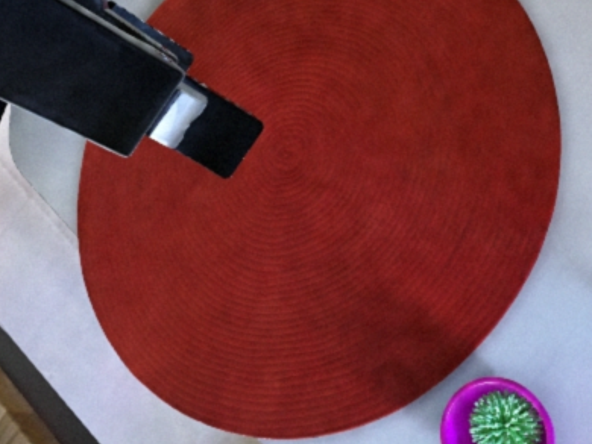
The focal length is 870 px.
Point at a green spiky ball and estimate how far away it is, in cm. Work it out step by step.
Location: (512, 417)
Edges: (470, 415), (540, 438)
Size in the image = sqrt((540 - 470)**2 + (438 - 415)**2) = 74 px
Actual size ~ 3.7 cm
Distance from the camera = focal length * actual size / size in the image = 870 * 3.7 / 74 = 43.5 cm
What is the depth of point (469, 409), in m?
0.478
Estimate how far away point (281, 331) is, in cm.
56.1
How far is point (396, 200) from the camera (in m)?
0.550
